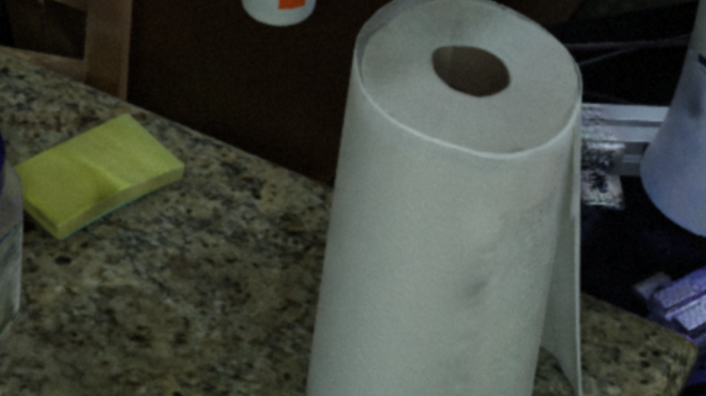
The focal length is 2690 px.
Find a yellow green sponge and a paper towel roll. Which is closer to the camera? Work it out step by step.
Yellow green sponge: pixel (82, 192), depth ≈ 184.6 cm
Paper towel roll: pixel (417, 333), depth ≈ 163.2 cm
Depths: 163.2 < 184.6
Closer: paper towel roll
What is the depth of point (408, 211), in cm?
157.7
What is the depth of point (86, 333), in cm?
176.8
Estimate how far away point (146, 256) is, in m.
1.83
